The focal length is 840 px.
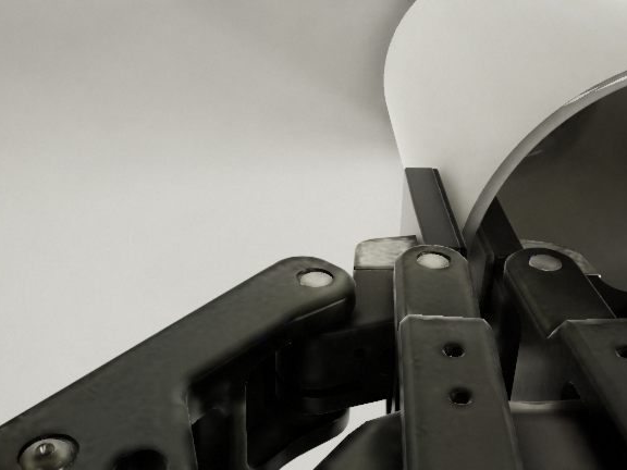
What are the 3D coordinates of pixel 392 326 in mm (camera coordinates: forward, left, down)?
(125, -12, 14)

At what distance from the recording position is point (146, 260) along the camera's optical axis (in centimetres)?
30.5

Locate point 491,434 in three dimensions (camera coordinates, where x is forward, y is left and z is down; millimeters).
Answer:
(87, -19, 21)

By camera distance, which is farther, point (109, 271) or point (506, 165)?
point (109, 271)

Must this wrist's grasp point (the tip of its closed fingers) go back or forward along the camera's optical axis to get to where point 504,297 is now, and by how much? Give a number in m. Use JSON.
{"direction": "back", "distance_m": 0.043}

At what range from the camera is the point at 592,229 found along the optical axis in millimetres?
234

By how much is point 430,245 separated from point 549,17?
6.8 cm

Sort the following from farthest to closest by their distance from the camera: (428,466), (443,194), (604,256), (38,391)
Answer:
(38,391) > (604,256) > (443,194) > (428,466)

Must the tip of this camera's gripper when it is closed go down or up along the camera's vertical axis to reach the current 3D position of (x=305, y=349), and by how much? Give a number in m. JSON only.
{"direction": "down", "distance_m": 0.021}

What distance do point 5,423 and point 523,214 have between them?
18.6 centimetres

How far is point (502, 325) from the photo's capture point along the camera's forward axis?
13.3cm

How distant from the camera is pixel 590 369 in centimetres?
9.9

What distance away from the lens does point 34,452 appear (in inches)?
3.50

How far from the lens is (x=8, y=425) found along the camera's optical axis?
3.68 inches

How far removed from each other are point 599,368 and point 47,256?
0.242 metres

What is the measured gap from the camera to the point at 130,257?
0.304 meters

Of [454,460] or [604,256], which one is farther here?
[604,256]

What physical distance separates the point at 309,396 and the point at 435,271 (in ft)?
0.088

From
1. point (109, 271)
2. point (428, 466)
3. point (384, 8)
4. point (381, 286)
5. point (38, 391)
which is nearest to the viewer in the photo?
point (428, 466)

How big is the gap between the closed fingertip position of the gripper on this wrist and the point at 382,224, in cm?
12.8

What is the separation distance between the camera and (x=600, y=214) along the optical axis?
0.237 metres

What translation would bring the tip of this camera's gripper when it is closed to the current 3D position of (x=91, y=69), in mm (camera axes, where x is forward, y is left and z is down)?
(99, 98, -49)

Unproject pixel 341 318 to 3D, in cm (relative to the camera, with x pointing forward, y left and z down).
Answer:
(12.1, -0.4, 1.2)

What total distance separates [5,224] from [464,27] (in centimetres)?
17.9

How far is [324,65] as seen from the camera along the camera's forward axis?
0.277 meters

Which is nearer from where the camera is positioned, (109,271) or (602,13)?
(602,13)
